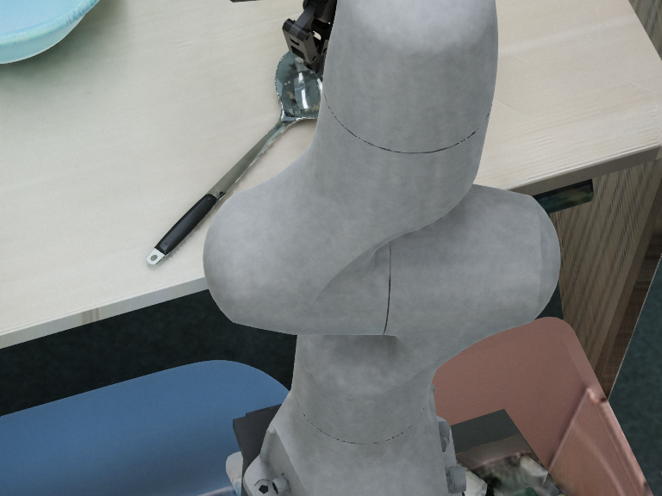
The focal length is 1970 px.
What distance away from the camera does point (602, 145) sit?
75.00 inches

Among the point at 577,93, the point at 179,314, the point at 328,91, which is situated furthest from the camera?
the point at 179,314

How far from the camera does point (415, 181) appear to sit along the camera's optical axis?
125.7cm

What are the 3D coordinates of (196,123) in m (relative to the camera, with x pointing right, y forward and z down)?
(-0.128, 1.887, -0.119)

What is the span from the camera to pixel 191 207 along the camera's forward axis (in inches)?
72.33

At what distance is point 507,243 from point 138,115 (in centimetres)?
60.7

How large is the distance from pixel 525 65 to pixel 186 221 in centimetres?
38.4

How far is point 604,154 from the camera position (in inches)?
74.78

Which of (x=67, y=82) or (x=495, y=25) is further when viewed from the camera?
(x=67, y=82)

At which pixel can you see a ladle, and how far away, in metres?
(293,95), 1.906 metres

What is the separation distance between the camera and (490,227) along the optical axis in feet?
4.526

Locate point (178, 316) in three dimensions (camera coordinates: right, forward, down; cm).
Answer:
(-20.3, 263.3, 9.2)

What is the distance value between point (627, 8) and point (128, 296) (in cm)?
60.2

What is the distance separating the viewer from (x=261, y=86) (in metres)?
1.915

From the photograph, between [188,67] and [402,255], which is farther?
[188,67]

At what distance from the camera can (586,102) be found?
76.02 inches

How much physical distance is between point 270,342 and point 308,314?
1.247 meters

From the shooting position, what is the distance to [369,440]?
1553 millimetres
